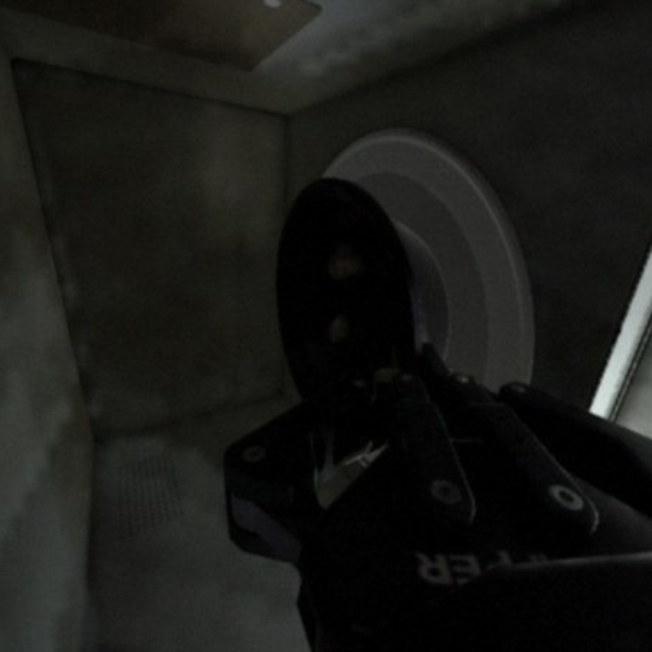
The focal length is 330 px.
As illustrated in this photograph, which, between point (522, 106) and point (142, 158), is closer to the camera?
point (522, 106)

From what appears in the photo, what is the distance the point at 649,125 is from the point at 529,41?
0.069m

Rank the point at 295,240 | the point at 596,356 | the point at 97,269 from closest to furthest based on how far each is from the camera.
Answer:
the point at 596,356 < the point at 295,240 < the point at 97,269

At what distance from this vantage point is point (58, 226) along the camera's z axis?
0.301m

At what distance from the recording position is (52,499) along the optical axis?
0.665ft

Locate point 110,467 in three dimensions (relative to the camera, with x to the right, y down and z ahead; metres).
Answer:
(-0.211, 0.140, 0.347)

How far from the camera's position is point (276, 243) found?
402mm

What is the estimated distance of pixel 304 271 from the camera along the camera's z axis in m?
0.294

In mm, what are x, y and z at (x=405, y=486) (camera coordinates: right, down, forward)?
(19, 38, 79)

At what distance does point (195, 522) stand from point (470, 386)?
278 millimetres

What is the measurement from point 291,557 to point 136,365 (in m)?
0.354

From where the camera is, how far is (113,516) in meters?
0.297

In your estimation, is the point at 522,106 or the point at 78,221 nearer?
the point at 522,106

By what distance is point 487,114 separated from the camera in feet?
0.543

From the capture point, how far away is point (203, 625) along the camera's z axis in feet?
0.740

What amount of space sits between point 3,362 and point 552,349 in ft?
0.835

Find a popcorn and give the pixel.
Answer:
(343, 265)

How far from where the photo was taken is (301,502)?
0.080m
